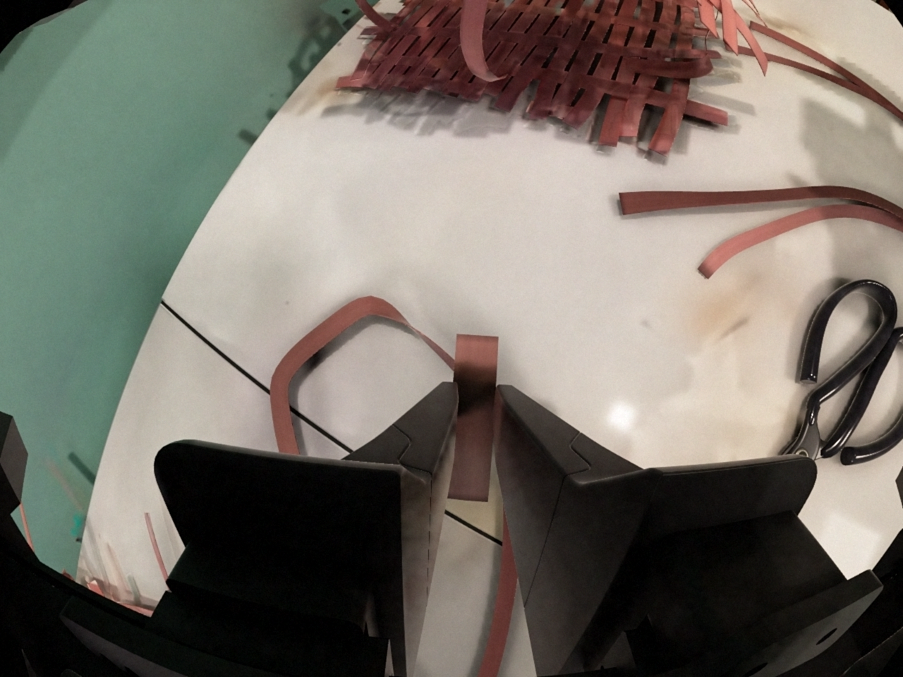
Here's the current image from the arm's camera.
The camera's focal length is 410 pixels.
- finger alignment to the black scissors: 19.1 centimeters right and 0.8 centimeters up
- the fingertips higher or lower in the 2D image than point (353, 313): lower
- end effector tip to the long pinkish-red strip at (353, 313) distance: 9.3 centimeters
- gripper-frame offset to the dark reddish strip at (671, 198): 9.8 centimeters right, 5.8 centimeters up and 8.2 centimeters forward
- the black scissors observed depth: 12.0 centimeters
